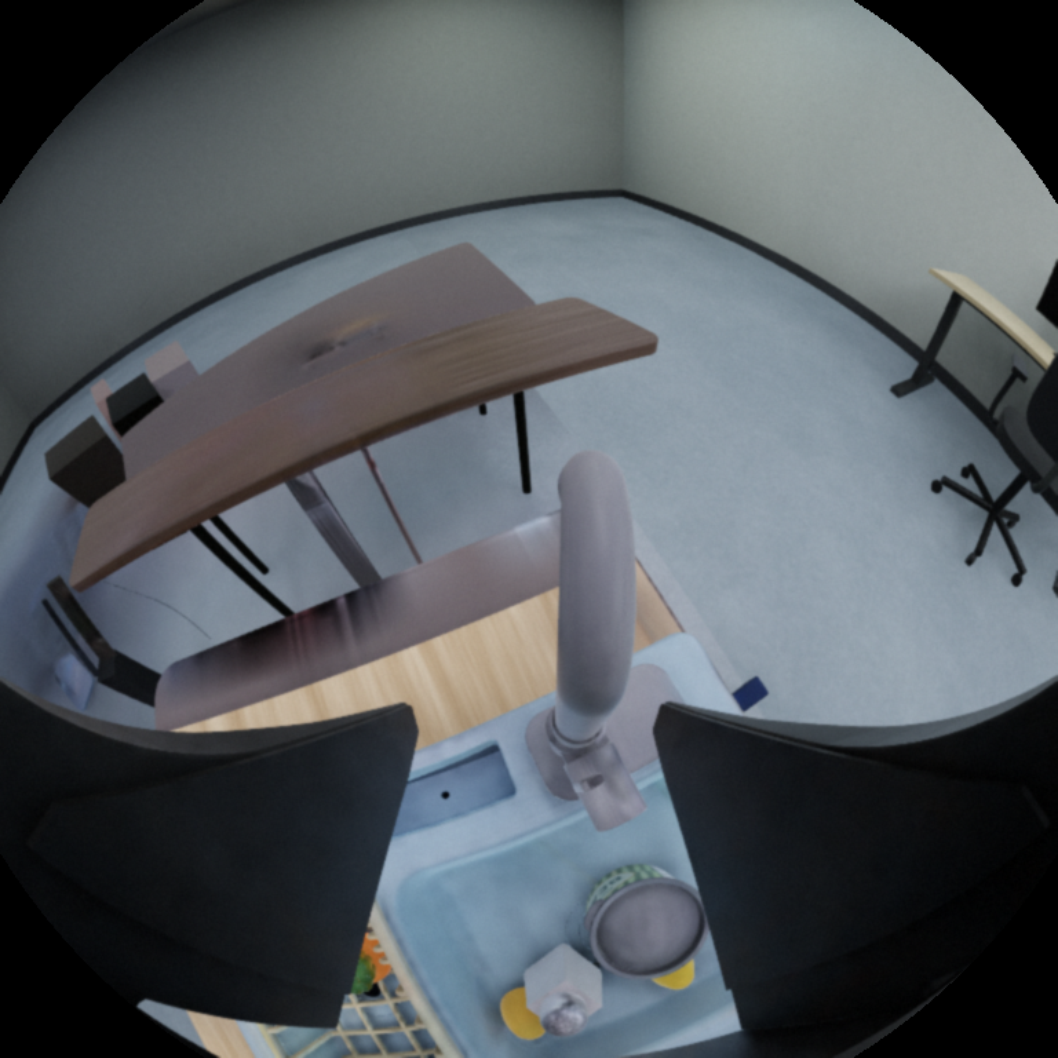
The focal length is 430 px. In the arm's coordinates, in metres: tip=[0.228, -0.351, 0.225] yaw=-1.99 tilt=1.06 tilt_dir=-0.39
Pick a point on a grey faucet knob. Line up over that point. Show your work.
Grey faucet knob: at (615, 795)
Going straight down, the gripper lands at: (545, 757)
Gap right in the image: about 0.030 m
Gap up in the image: about -0.023 m
Image right, in the arm's axes = (cos(yaw), sin(yaw)) = (cos(-1.99), sin(-1.99)) = (-0.407, -0.913)
Image up, in the arm's axes = (-sin(yaw), cos(yaw)) = (0.913, -0.407)
Move = gap right * image right + gap up * image up = 0.030 * (-0.407, -0.913) + (-0.023) * (0.913, -0.407) = (-0.033, -0.018) m
Target = tip + move = (0.228, -0.351) + (-0.033, -0.018) = (0.195, -0.369) m
Distance to move = sqrt((-0.033)^2 + (-0.018)^2) = 0.038 m
Lined up before moving (within 0.02 m)? 0.038 >= 0.02, so no
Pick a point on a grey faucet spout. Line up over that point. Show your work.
Grey faucet spout: at (591, 583)
Going straight down, the gripper lands at: (545, 757)
Gap right in the image: about 0.013 m
Gap up in the image: about 0.027 m
Image right, in the arm's axes = (cos(yaw), sin(yaw)) = (cos(-1.99), sin(-1.99)) = (-0.407, -0.913)
Image up, in the arm's axes = (-sin(yaw), cos(yaw)) = (0.913, -0.407)
Move = gap right * image right + gap up * image up = 0.013 * (-0.407, -0.913) + 0.027 * (0.913, -0.407) = (0.019, -0.023) m
Target = tip + move = (0.228, -0.351) + (0.019, -0.023) = (0.247, -0.374) m
Distance to move = sqrt(0.019^2 + (-0.023)^2) = 0.030 m
Lined up before moving (within 0.02 m)? 0.030 >= 0.02, so no
